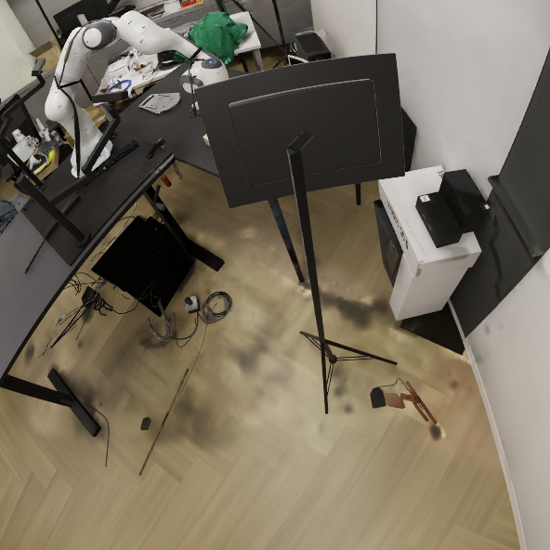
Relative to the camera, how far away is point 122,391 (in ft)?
6.152

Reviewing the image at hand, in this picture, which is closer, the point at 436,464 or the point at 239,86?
the point at 239,86

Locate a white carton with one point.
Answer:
(469, 250)

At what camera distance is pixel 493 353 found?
130.5 cm

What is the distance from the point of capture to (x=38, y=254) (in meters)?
1.275

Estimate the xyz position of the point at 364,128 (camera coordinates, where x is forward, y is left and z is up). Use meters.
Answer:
(0.506, -0.134, 0.228)

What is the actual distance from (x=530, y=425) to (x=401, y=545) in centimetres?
82.5

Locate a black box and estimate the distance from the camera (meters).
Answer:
[460, 204], 1.129 meters

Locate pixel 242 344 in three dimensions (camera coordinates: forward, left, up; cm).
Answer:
(186.7, 17.4, -36.8)

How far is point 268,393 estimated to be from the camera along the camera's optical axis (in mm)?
1718

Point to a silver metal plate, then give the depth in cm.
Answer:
[153, 104], 177.5 cm

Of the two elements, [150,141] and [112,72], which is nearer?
[150,141]

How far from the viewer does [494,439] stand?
4.472 ft

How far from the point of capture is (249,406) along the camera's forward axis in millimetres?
1706

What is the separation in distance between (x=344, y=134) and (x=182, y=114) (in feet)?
4.777

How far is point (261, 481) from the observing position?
1.519 m

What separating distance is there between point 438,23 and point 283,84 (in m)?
1.016

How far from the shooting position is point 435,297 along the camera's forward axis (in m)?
1.549

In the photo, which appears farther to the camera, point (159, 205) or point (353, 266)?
point (353, 266)

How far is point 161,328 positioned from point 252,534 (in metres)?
1.248
